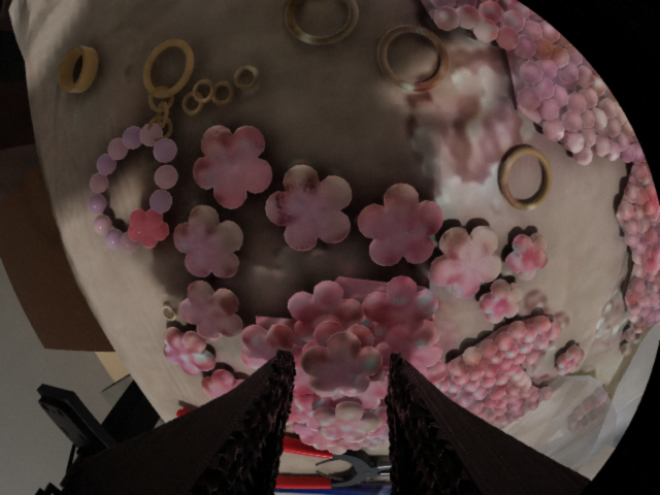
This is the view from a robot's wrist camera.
I want to know how far the small gold jump rings near column 194, row 94 is from the camera.
Answer:
82 mm from the camera.
What's the distance from my viewpoint to the large pink flower bead near column 240, row 174?
Answer:
Roughly 87 mm from the viewpoint.
Give me the depth of point column 19, row 276.
Answer:
That's 348 mm.
Which one is more in the foreground, point column 573, row 132 or point column 459, row 353?
Answer:
Pretty sure it's point column 573, row 132.
Could you estimate how far point column 428, row 387 is from the camera?
Answer:
Looks like 67 mm.
Checking: how far is point column 537, row 345 from my camera right now?
Answer:
The camera is 104 mm from point column 537, row 345.
What's the length of the vector from the small gold jump rings near column 194, row 94 to point column 347, row 153?
Answer:
About 55 mm, straight-line.
